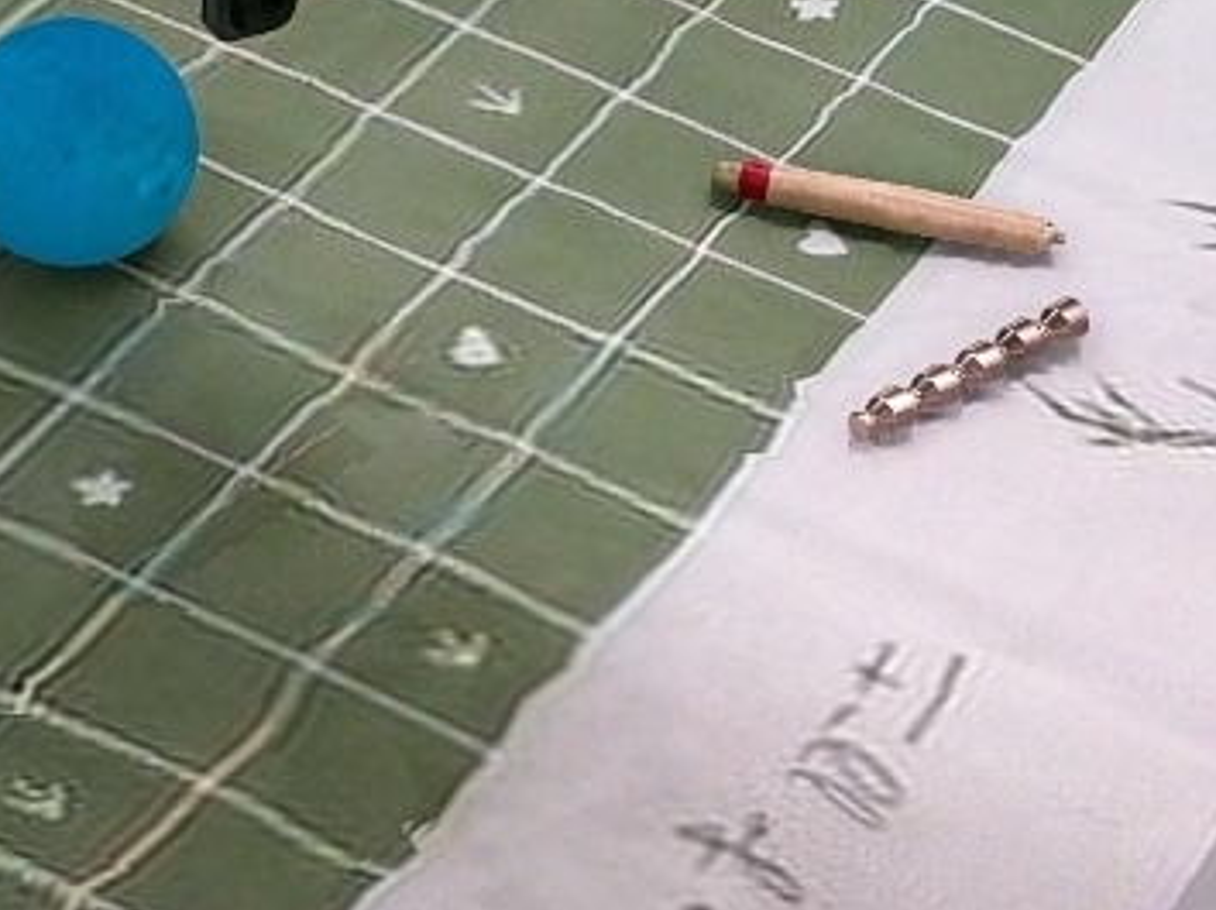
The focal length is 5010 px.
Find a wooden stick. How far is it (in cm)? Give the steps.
Location: (1004, 228)
Edges: (711, 170), (1064, 241)
Span in the image = sqrt((1064 - 711)^2 + (241 - 170)^2) = 360 px
Actual span: about 9.6 cm
Depth = focal length * actual span / span in the image = 5010 * 9.6 / 360 = 133.6 cm
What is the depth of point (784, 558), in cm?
123.6
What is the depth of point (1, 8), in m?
1.364
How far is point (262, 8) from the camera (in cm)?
119.3
